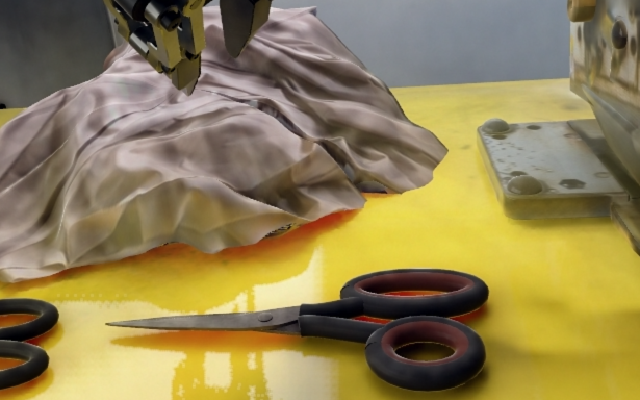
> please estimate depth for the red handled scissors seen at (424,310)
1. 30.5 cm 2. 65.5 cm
1
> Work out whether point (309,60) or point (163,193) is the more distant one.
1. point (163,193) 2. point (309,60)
2
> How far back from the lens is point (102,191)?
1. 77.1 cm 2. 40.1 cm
2
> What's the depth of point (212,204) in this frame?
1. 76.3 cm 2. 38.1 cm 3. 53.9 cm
2
